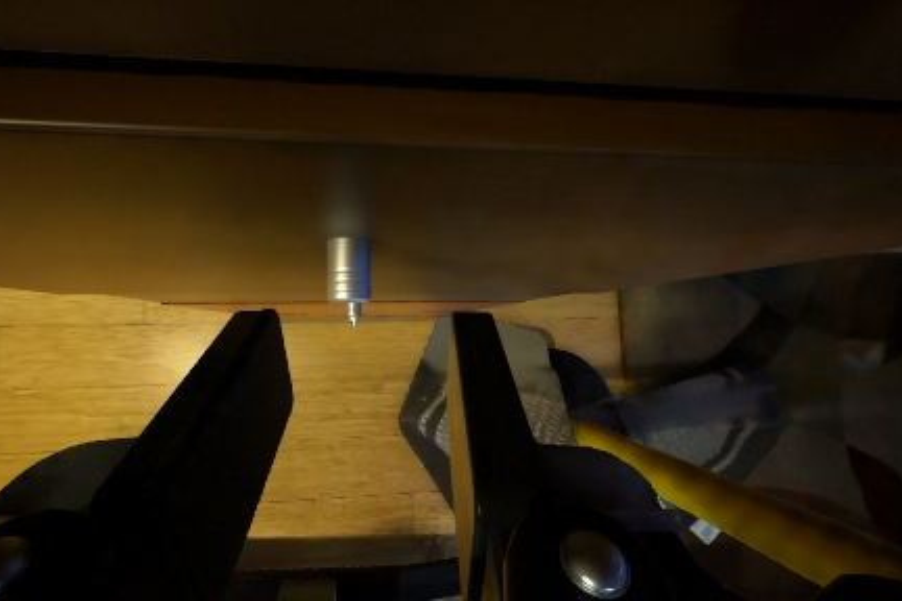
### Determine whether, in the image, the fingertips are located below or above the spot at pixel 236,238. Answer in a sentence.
In the image, the fingertips are below the spot at pixel 236,238.

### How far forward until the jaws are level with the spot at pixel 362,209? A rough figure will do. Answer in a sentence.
In the gripper's forward direction, the gap from the tips to the spot at pixel 362,209 measures 2 cm.

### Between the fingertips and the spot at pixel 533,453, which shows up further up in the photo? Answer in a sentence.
In the photo, the fingertips appear further up.

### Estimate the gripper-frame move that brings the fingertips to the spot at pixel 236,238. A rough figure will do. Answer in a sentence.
Relative to the jaws and in their own frame, the spot at pixel 236,238 is 4 cm to the left, 1 cm up and 4 cm forward.

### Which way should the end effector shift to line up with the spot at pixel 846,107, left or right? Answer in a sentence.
In the photo, the spot at pixel 846,107 is found to the right of the gripper.

